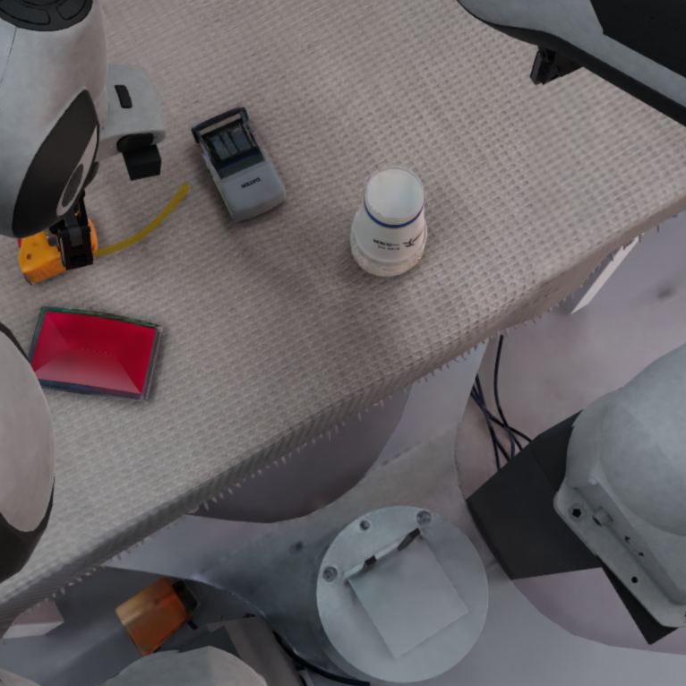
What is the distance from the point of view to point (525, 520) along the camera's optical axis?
1216 mm

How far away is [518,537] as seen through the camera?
51.74 inches

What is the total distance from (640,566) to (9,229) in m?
0.620

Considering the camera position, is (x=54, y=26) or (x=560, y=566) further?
(x=560, y=566)

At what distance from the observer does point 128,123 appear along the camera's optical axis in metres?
0.781

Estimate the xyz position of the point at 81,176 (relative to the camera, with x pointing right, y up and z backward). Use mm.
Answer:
(-183, 116, -694)

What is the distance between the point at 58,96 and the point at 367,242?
0.367 meters

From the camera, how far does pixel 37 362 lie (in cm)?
96.1

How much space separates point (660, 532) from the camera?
32.89 inches

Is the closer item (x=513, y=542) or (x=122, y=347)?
(x=122, y=347)

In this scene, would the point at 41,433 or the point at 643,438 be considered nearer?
the point at 41,433

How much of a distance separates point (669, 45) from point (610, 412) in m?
0.276

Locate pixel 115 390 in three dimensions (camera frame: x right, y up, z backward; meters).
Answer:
(-0.219, -0.046, -0.955)

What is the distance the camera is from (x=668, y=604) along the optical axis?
0.901 m

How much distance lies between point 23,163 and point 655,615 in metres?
0.663

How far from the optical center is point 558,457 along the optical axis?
3.081 feet

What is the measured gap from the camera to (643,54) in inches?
15.48

